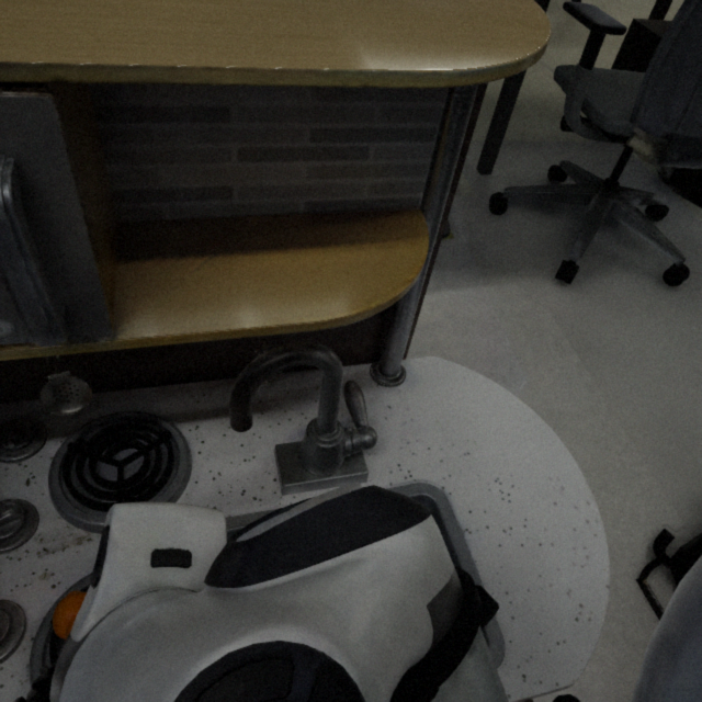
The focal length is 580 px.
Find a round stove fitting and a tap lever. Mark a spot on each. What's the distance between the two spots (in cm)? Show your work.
Round stove fitting: pixel (18, 432), depth ~ 57.8 cm
Tap lever: pixel (360, 431), depth ~ 58.9 cm
Offset across the image ~ 34.4 cm
Depth offset = 58.9 - 57.8 = 1.1 cm
Distance = sqrt(offset across the image**2 + depth offset**2) = sqrt(34.4**2 + 1.1**2) = 34.4 cm
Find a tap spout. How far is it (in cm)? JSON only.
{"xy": [314, 354], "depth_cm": 46.5}
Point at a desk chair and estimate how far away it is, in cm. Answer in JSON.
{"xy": [664, 123], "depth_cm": 148.2}
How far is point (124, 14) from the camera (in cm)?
29.7
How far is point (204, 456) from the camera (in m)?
0.60
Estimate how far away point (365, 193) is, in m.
0.50
